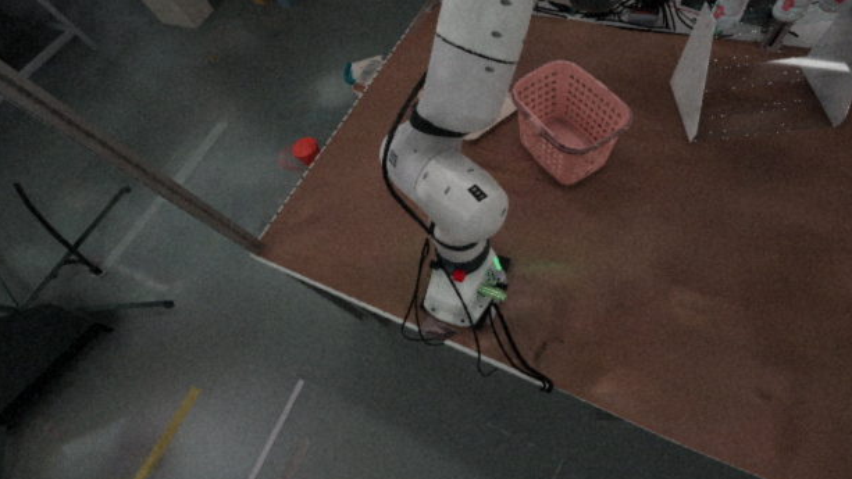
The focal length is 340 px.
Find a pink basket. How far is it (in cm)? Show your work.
Pixel: (573, 160)
Opposite edges: (524, 75), (607, 158)
Size in pixels = sqrt((607 - 524)^2 + (158 - 75)^2) = 117 px
Physical size: about 31.4 cm
Depth = focal length * physical size / size in pixels = 340 * 31.4 / 117 = 91.2 cm
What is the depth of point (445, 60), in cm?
41.5
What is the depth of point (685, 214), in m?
0.860
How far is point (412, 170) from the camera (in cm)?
52.7
